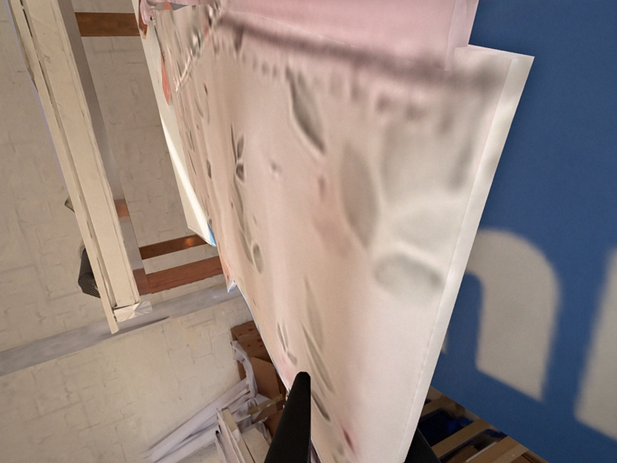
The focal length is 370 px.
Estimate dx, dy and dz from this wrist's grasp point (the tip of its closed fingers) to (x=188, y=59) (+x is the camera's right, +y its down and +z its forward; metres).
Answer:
(-0.048, -0.098, 0.031)

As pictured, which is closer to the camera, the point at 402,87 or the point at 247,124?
the point at 402,87

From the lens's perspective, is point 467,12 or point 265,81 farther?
point 265,81

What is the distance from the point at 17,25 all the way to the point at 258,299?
2.797 ft

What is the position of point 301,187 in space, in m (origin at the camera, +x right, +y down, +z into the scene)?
(-0.001, -0.008, 0.065)

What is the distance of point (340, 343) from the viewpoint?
0.065 metres

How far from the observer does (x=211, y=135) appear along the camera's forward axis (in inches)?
4.96

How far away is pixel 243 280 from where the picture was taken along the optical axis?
0.471 feet

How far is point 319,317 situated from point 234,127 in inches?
2.01

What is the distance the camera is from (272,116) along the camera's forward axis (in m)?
0.068

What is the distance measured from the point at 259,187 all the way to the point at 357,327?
0.041 m

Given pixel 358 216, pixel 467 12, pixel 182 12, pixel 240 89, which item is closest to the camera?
pixel 467 12

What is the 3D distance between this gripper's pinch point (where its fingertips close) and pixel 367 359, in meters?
0.043

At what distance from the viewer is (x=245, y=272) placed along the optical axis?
0.131 metres

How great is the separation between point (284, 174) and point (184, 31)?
0.078m

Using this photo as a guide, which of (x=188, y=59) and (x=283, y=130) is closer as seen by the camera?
(x=283, y=130)

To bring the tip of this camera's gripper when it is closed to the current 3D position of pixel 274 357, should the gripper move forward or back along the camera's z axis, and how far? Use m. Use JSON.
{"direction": "forward", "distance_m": 0.032}

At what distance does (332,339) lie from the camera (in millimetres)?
67

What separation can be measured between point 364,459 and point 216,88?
3.65 inches

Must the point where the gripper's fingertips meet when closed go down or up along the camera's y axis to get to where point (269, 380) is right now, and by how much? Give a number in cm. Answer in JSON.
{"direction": "down", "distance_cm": 54.7}

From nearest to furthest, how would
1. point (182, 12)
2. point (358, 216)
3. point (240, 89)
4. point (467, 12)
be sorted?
point (467, 12), point (358, 216), point (240, 89), point (182, 12)

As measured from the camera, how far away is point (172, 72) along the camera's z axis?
180 millimetres

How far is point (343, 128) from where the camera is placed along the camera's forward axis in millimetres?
48

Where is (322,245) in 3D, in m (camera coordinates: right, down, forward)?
(0.002, 0.002, 0.062)

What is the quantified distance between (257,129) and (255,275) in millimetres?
53

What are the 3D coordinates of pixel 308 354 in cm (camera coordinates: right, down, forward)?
(0.0, 2.7, 8.4)

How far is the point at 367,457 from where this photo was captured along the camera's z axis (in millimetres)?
70
